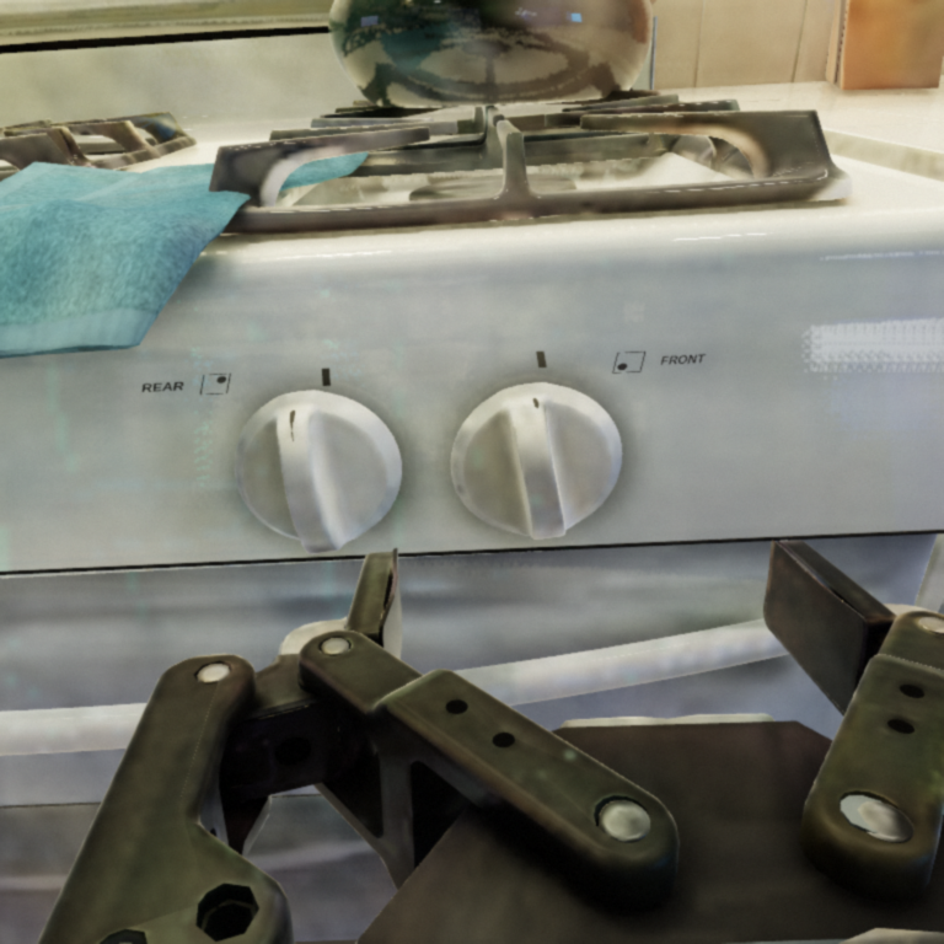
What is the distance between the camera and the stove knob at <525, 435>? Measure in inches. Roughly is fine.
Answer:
8 inches, roughly.
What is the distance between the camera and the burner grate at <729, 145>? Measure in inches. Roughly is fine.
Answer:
14 inches, roughly.
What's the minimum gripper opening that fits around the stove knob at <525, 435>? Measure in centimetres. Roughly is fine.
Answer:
Around 6 centimetres across.
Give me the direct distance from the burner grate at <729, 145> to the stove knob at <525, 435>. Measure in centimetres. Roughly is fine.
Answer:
~24 centimetres
